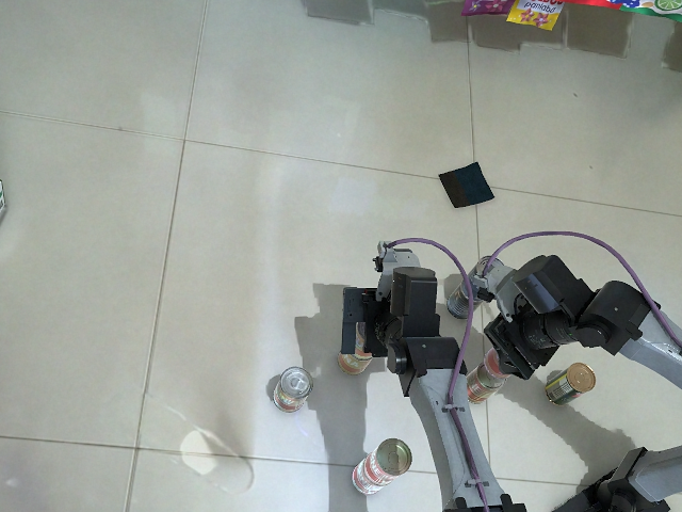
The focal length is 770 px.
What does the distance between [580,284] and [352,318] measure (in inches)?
12.70

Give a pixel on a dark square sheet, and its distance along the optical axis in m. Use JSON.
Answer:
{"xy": [470, 188], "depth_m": 1.558}

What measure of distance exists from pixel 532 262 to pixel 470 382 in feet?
1.088

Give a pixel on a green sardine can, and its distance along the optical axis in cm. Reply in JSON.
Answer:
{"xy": [565, 384], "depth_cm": 133.1}

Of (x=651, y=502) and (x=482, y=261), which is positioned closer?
(x=651, y=502)

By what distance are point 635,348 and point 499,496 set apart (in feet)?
0.943

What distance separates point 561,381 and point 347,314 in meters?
0.454

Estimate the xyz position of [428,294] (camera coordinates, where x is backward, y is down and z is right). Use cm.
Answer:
(-99.2, 5.0, 11.3)

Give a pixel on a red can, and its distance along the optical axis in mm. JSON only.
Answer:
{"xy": [358, 475], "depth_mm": 1212}

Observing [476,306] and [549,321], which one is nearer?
[549,321]

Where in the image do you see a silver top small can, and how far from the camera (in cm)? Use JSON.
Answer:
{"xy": [292, 394], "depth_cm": 121.6}

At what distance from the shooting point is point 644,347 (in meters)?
0.961

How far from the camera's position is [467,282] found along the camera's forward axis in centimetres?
103.6

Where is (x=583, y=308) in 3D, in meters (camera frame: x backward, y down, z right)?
(-1.027, 0.070, 0.323)

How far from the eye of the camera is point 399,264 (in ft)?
3.610

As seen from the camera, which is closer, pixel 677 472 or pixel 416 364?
pixel 416 364

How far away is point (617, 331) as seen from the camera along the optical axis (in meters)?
0.968

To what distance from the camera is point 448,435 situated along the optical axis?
0.867m

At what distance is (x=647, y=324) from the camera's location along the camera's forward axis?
3.175 ft

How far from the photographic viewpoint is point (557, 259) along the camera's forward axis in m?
1.028

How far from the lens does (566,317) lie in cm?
104.0
